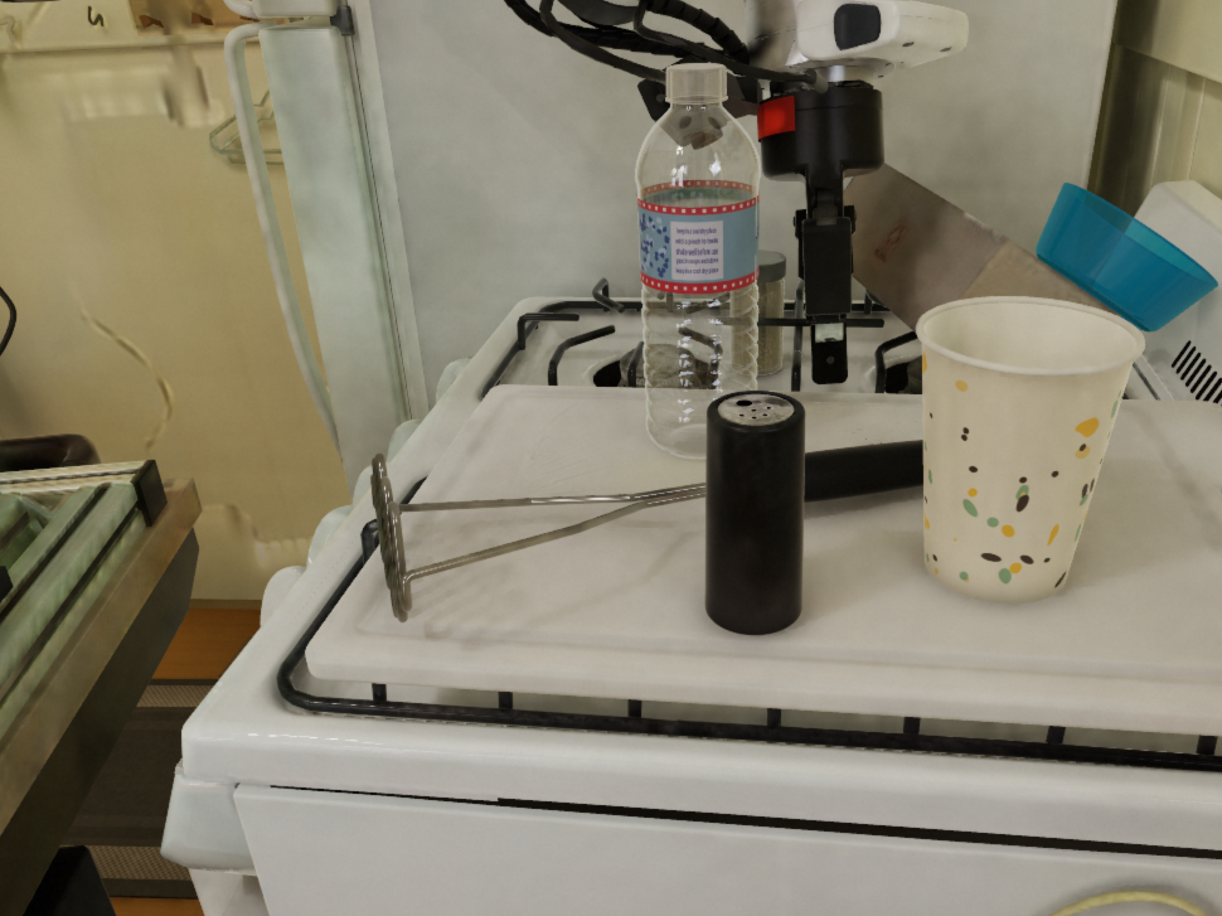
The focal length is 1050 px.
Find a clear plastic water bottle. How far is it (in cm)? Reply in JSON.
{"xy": [688, 369], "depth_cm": 53.9}
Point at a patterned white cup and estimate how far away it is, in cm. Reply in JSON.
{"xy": [1009, 386], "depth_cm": 38.8}
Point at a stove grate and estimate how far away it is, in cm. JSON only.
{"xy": [523, 332], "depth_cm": 84.6}
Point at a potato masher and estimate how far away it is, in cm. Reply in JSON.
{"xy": [379, 495], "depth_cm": 45.1}
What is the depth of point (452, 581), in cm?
47.0
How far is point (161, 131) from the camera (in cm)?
177.0
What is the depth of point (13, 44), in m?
1.718
